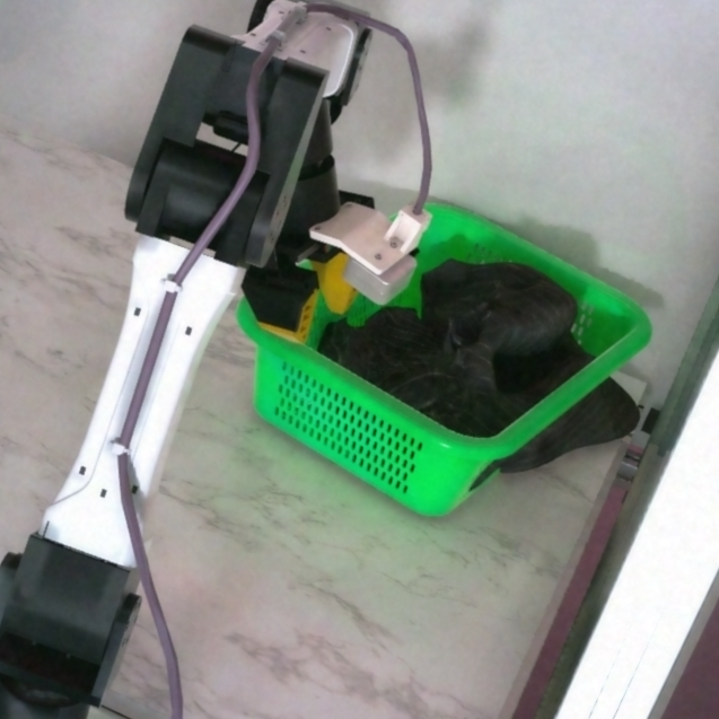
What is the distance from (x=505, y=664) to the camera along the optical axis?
1392mm

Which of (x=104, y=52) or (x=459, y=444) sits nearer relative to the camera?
(x=459, y=444)

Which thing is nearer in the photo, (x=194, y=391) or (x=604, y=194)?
(x=194, y=391)

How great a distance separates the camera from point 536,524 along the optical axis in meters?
1.558

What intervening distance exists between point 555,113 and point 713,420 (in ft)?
3.772

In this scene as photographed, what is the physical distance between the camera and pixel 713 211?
5.625 ft

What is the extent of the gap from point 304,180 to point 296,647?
346mm

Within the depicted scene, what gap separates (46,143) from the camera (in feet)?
6.217

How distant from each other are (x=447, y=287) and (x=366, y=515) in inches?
12.13

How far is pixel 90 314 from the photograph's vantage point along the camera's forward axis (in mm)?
1646

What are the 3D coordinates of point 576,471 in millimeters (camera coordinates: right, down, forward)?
(194, 100, 1644)

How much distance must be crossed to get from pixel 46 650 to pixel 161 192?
290 mm

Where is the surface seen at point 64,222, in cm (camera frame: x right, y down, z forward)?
(-28.3, -13.1, 176.9)

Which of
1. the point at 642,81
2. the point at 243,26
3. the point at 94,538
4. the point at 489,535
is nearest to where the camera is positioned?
the point at 94,538

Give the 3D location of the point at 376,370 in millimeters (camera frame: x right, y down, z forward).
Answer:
(15, 10, 1605)

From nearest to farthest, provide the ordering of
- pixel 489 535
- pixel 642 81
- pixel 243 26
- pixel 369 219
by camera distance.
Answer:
1. pixel 369 219
2. pixel 489 535
3. pixel 642 81
4. pixel 243 26

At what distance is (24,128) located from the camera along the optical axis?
6.269 feet

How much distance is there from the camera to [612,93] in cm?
169.8

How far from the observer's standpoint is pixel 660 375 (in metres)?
1.804

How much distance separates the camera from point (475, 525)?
1533 mm

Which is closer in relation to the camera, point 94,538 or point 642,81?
point 94,538

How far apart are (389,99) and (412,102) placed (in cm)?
2.3

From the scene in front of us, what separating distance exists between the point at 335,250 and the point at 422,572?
0.267 m
